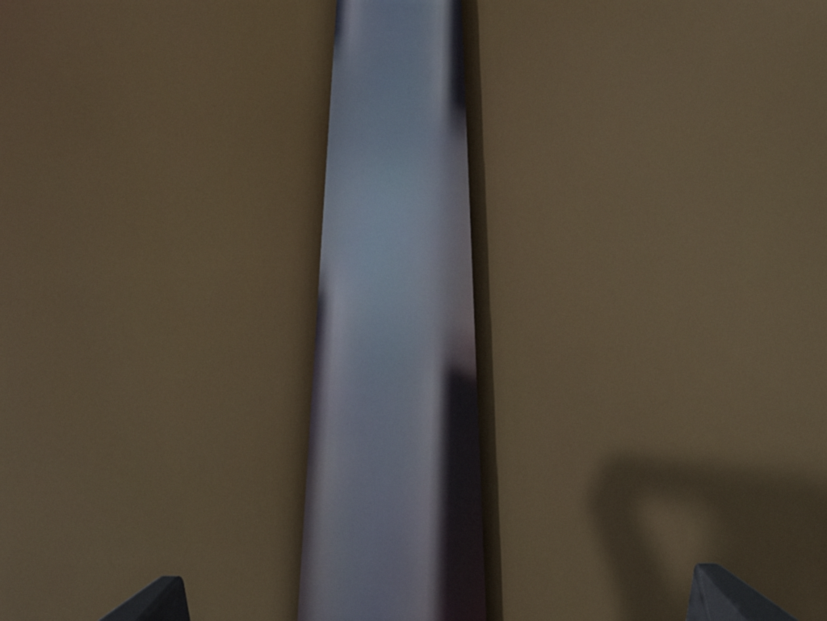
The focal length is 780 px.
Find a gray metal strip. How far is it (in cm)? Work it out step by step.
Position in the image: (379, 195)
Opposite edges: (317, 310), (474, 310)
Span in pixels = 474 - 317 = 157 px
Actual span ≈ 4.4 cm
Depth = focal length * actual span / span in pixels = 780 * 4.4 / 157 = 21.9 cm
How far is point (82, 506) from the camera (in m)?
0.217
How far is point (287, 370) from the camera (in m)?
0.225
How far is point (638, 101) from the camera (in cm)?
24.1
